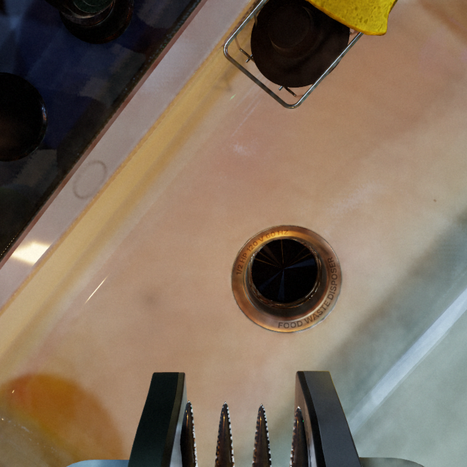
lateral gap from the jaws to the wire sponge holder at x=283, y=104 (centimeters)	3.8 to the right
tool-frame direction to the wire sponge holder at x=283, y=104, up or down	up
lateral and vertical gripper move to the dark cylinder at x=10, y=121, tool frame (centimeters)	12.9 to the left and 4.4 up
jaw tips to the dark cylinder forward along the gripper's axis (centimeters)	24.6
